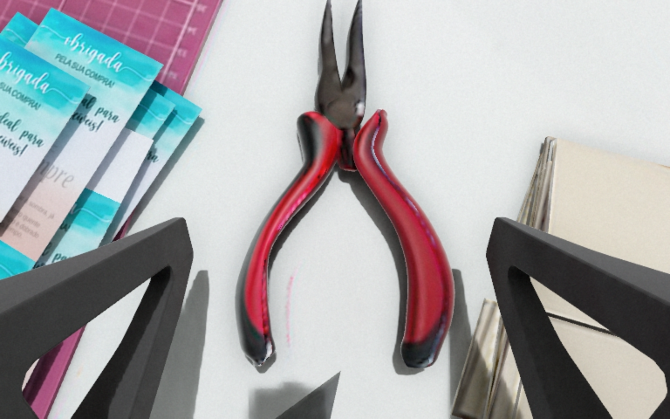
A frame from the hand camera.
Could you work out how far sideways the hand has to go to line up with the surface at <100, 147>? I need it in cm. 8.2 to the left
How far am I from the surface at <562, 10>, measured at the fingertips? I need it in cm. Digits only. 13.2
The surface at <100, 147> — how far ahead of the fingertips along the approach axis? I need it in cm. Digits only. 3.3
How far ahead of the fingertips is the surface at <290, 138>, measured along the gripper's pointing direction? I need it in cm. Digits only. 4.9
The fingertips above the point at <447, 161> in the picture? no
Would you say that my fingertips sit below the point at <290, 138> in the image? yes
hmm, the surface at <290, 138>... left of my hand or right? left
